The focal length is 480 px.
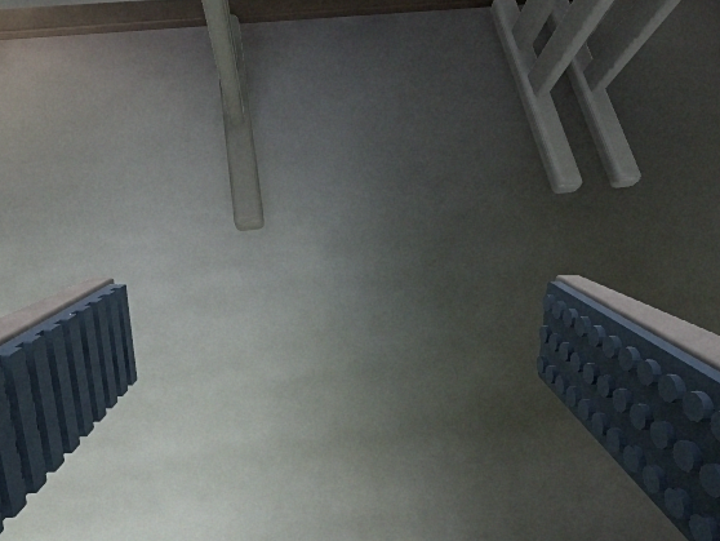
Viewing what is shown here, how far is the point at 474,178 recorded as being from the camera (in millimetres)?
790

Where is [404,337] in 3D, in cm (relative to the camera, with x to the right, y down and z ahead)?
(6.3, 9.7, 68.6)

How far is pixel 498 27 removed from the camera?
2.916 ft

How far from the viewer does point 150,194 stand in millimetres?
716

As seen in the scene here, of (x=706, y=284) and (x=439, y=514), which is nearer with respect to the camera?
(x=439, y=514)

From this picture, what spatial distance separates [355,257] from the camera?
28.31 inches

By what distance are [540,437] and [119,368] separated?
2.231 ft

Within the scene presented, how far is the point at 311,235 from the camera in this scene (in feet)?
2.372

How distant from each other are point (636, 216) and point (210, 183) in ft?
2.264

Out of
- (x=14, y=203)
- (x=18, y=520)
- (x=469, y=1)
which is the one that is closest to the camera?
(x=18, y=520)

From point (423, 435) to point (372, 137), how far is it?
0.474 m

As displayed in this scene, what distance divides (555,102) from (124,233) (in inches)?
29.75

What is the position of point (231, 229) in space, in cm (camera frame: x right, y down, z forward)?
(-19.4, -6.2, 71.2)

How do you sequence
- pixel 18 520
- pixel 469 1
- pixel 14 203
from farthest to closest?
pixel 469 1 > pixel 14 203 > pixel 18 520

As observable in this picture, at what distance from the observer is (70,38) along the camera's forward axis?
2.613ft

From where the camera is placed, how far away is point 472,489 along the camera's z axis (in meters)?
0.626

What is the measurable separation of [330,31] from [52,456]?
0.922 metres

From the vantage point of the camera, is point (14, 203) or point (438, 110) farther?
point (438, 110)

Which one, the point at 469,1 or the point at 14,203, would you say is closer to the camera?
the point at 14,203

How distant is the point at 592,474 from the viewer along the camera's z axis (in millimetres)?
651

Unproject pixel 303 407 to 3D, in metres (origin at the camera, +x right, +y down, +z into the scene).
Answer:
(-0.076, 0.185, 0.637)

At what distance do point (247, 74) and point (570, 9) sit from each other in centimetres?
51.0

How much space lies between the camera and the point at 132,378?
8.7cm
